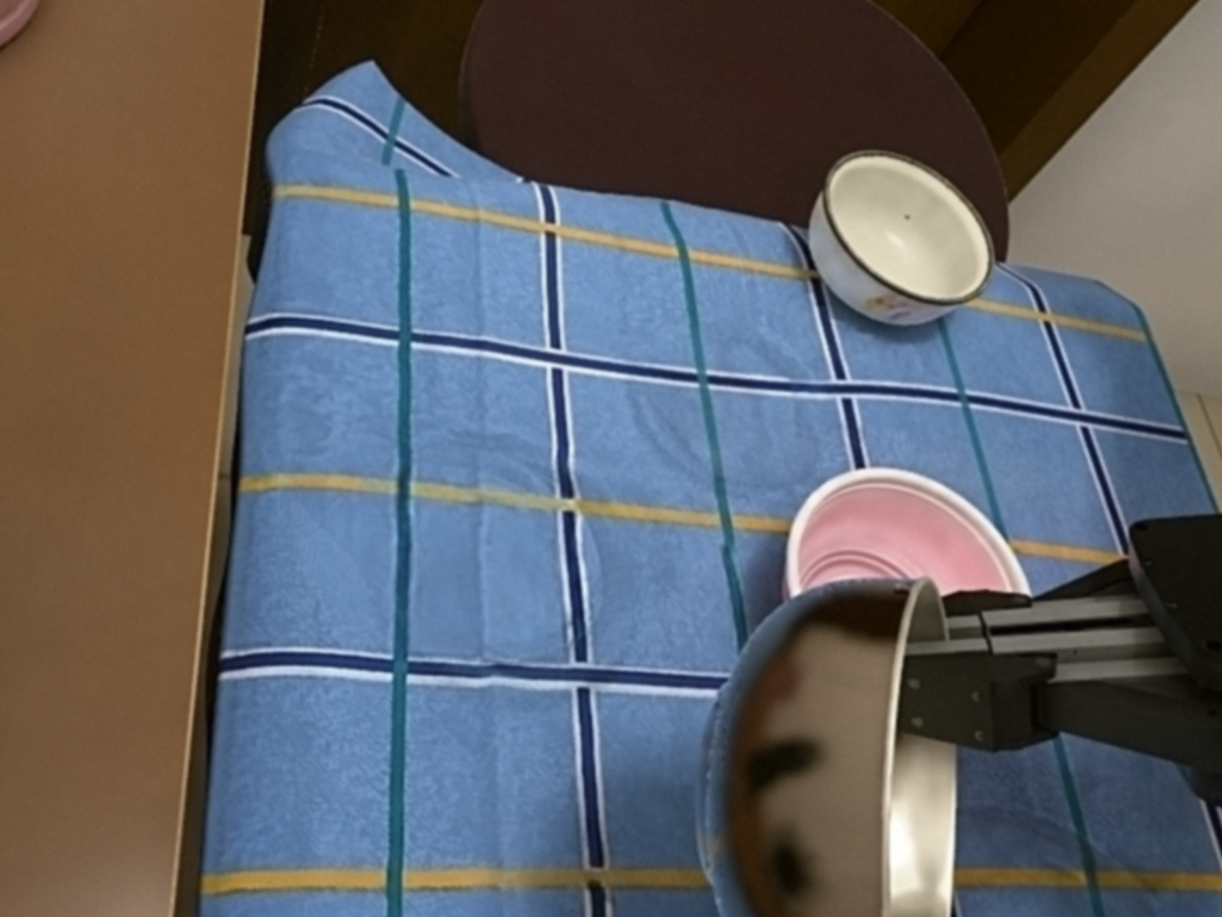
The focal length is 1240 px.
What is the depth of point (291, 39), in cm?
129.0
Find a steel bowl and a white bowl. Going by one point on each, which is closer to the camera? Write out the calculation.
Steel bowl: at (815, 781), depth ≈ 30.7 cm
White bowl: at (861, 241), depth ≈ 73.5 cm
Comparison: 30.7 < 73.5
Closer: steel bowl
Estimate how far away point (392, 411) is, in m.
0.569
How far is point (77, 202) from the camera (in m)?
0.523
